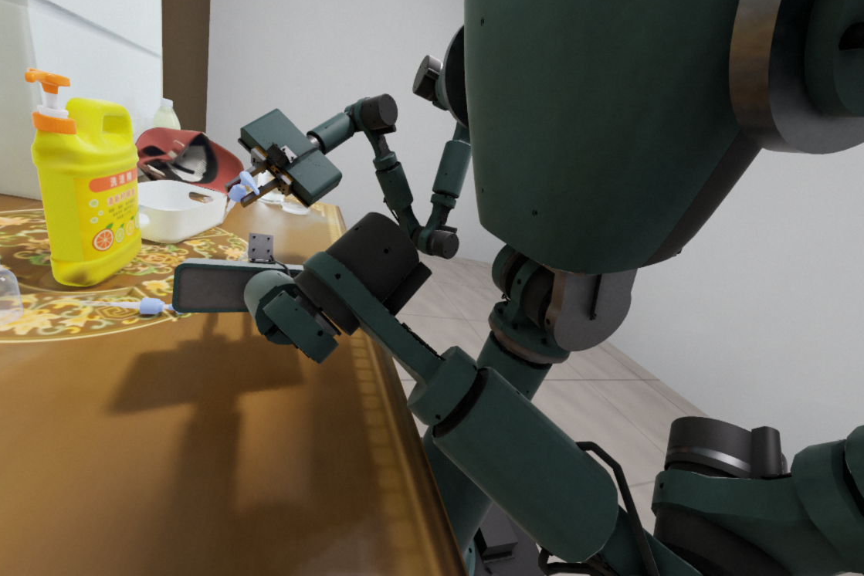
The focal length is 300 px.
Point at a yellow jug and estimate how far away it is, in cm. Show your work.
Location: (83, 210)
Edges: (74, 97), (106, 278)
Size in the image = √((106 - 74)² + (278 - 97)²) = 184 px
True size ≈ 22.7 cm
Distance from the camera = focal length · true size / size in the image = 300 · 22.7 / 184 = 37.0 cm
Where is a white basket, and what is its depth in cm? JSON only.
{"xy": [166, 212], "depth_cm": 52.9}
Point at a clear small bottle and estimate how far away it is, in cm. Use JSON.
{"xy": [1, 292], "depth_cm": 30.3}
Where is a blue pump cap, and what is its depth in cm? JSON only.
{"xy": [150, 309], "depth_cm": 37.7}
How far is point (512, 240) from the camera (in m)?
0.356
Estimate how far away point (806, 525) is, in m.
0.140
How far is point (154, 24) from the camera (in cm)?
81.9
